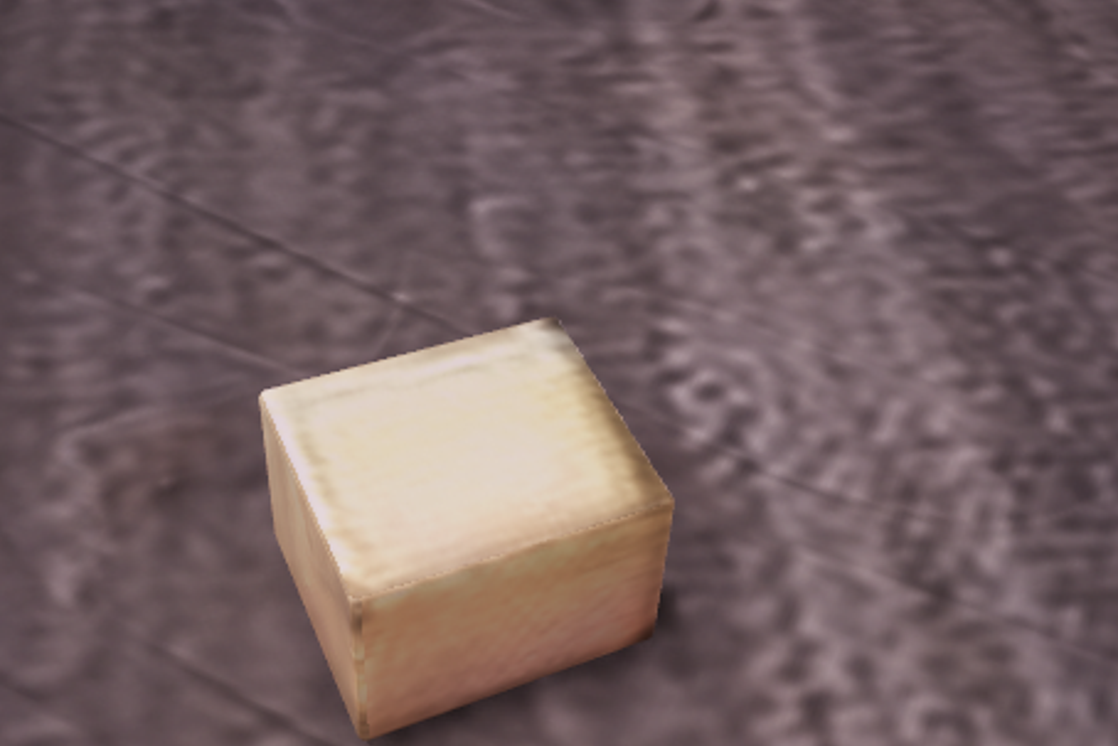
**The wooden block — how wide is it in reality?
A) 0.033 meters B) 0.068 meters C) 0.016 meters D) 0.008 meters**
B)

**What depth does the camera see the wooden block at?
A) 0.286 meters B) 0.192 meters C) 0.129 meters**
A)

